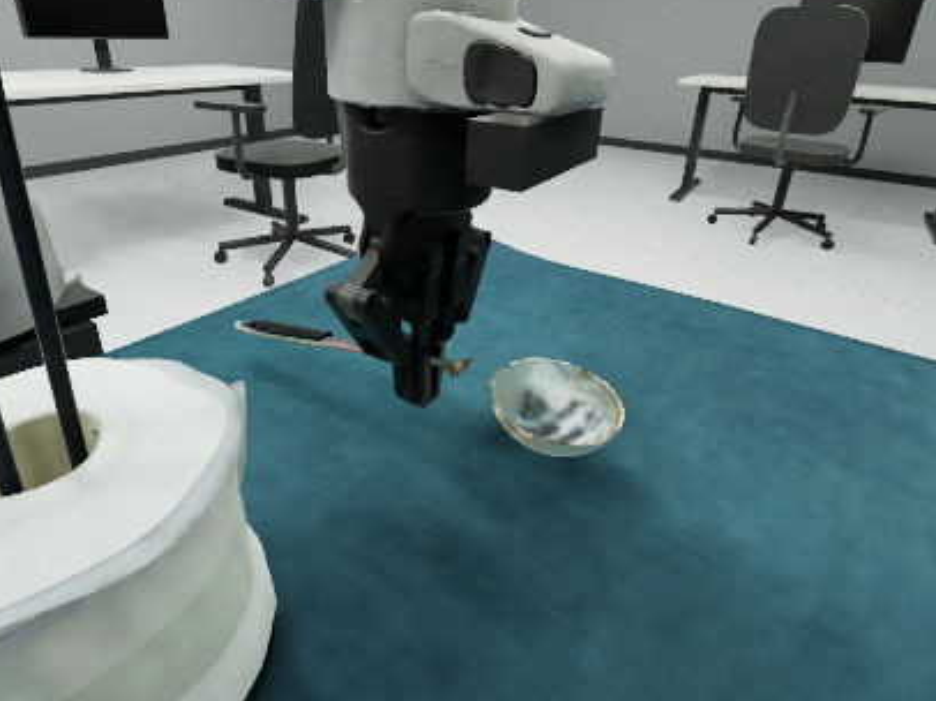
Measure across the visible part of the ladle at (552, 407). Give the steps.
Real size ~ 7.2 cm
Edges: (489, 386), (617, 429)
Apparent size = sqrt((617 - 489)**2 + (429 - 386)**2) = 135 px
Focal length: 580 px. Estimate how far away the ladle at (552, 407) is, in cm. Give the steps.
Depth = focal length * real size / apparent size = 580 * 7.2 / 135 = 30.9 cm
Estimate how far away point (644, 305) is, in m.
0.55
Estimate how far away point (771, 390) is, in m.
0.42
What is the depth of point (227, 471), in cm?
18.2
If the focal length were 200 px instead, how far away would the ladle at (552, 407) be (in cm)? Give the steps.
Depth = focal length * real size / apparent size = 200 * 7.2 / 135 = 10.7 cm
